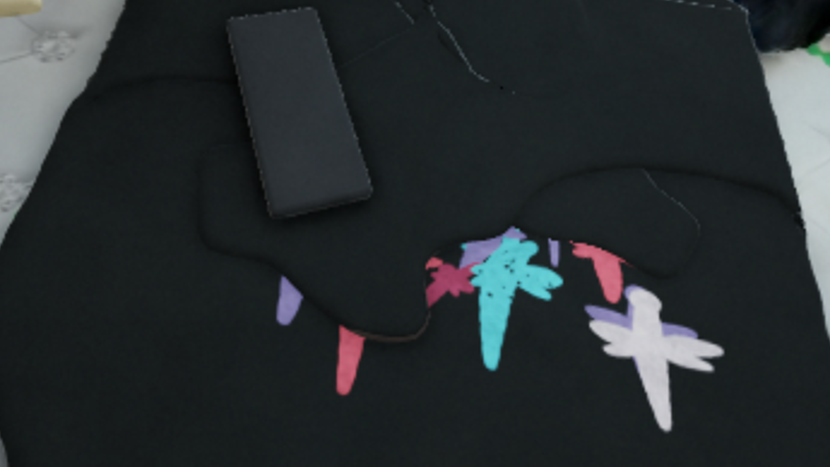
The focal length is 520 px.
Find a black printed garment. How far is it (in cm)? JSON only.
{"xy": [446, 405], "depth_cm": 31.8}
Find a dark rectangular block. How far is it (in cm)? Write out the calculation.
Location: (277, 63)
Endpoints: (248, 121), (343, 98)
Apparent size = √((343 − 248)² + (121 − 98)²) = 98 px
Actual size ≈ 7.1 cm
Distance from the camera = focal length × actual size ÷ apparent size = 520 × 7.1 ÷ 98 = 37.7 cm
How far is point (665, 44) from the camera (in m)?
0.48
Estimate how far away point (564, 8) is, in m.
0.47
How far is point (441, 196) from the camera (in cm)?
37.3
